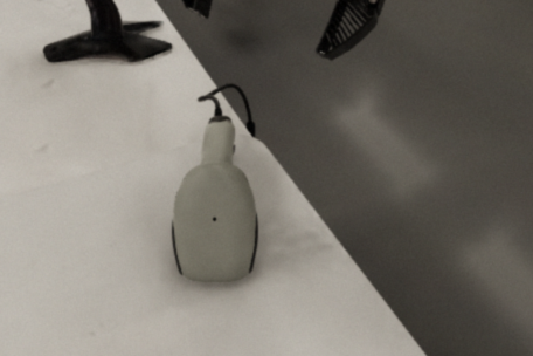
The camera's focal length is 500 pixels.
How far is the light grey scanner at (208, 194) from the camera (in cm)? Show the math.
Actual size ≈ 6.0 cm
Edge pixels: (176, 194), (253, 194)
Size in pixels = 253 − 176 = 77 px
Distance = focal length × actual size / size in pixels = 500 × 6.0 / 77 = 39.0 cm
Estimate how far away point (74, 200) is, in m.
0.47
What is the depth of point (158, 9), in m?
0.83
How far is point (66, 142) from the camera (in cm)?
58.9
